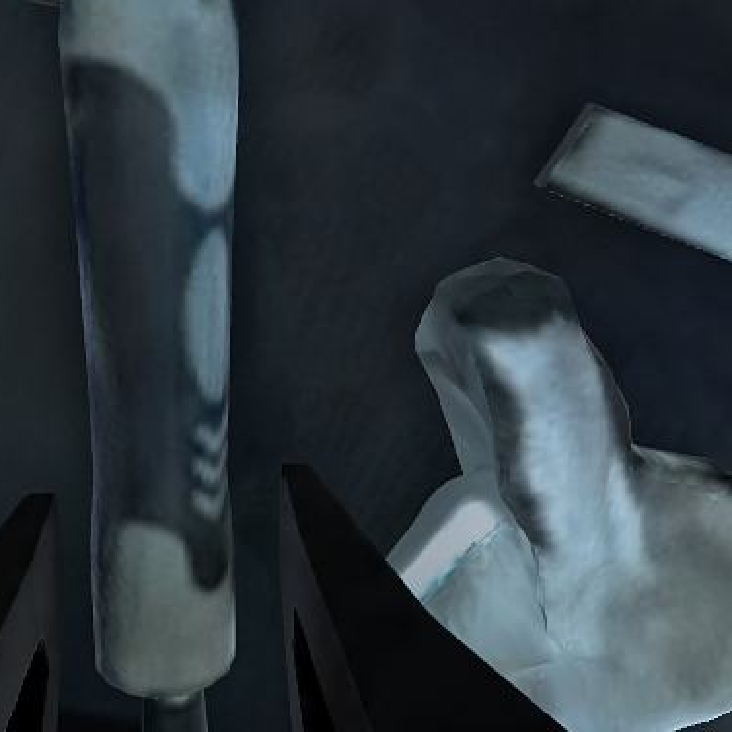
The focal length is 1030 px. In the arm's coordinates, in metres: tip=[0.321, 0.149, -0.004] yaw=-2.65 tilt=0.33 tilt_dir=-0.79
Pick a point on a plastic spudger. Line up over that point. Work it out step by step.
Plastic spudger: at (678, 205)
Going straight down, the gripper lands at: (177, 490)
Gap right in the picture ≈ 0.054 m
Gap up in the picture ≈ 0.035 m
Picture right, in the arm's axes = (cos(yaw), sin(yaw)) = (cos(-2.65), sin(-2.65)) = (-0.882, -0.472)
Picture up, in the arm's axes = (-sin(yaw), cos(yaw)) = (0.472, -0.882)
Move = gap right × picture right + gap up × picture up = 0.054 × (-0.882, -0.472) + 0.035 × (0.472, -0.882) = (-0.031, -0.056) m
Target = tip + move = (0.321, 0.149) + (-0.031, -0.056) = (0.290, 0.093) m
Length of the move = √((-0.031)² + (-0.056)²) = 0.064 m
Already lined up (within 0.02 m)? 0.064 ≥ 0.02, so no
